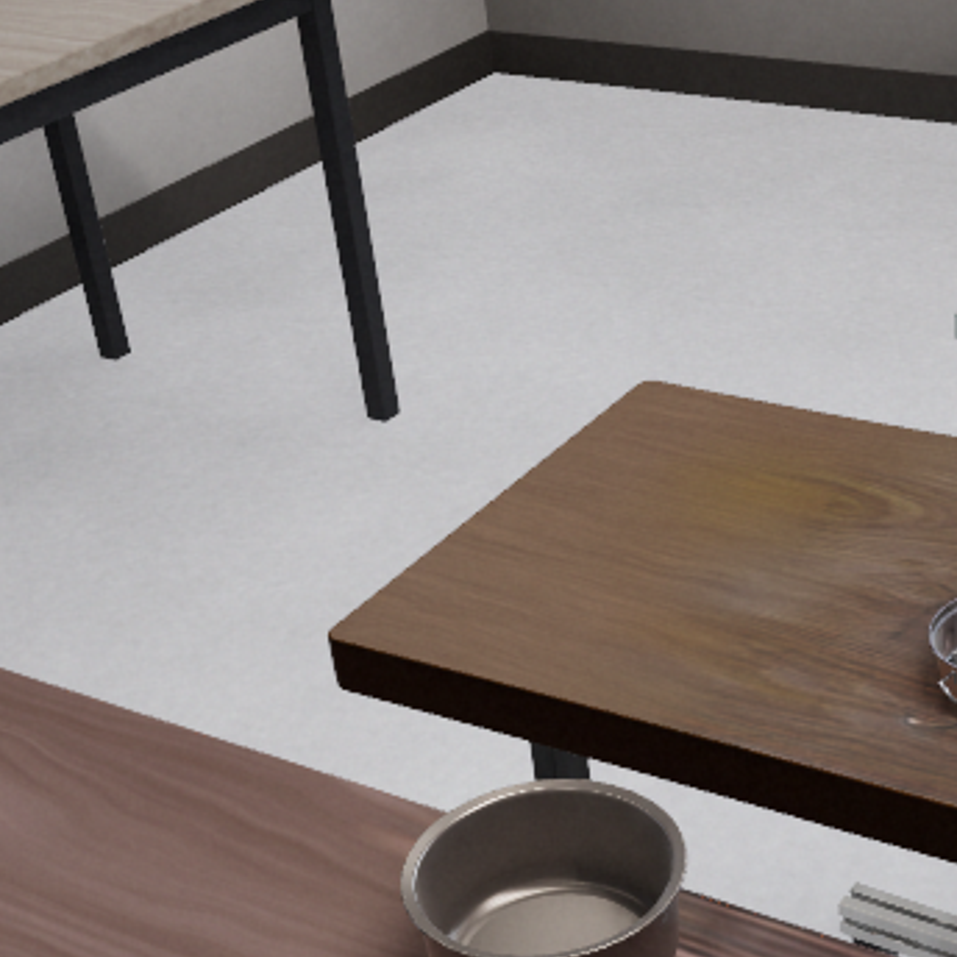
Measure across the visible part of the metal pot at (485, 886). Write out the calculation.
Real size ≈ 11.9 cm
Edges: (406, 906), (678, 906)
Size in pixels = 678 - 406 = 272 px
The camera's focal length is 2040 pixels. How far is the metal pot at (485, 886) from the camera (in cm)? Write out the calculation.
Depth = focal length · real size / size in pixels = 2040 · 11.9 / 272 = 89.2 cm
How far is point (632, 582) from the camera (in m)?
1.311
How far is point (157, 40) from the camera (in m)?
2.635
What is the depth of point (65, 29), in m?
2.618
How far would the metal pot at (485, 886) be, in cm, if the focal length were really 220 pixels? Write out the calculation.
Depth = focal length · real size / size in pixels = 220 · 11.9 / 272 = 9.6 cm
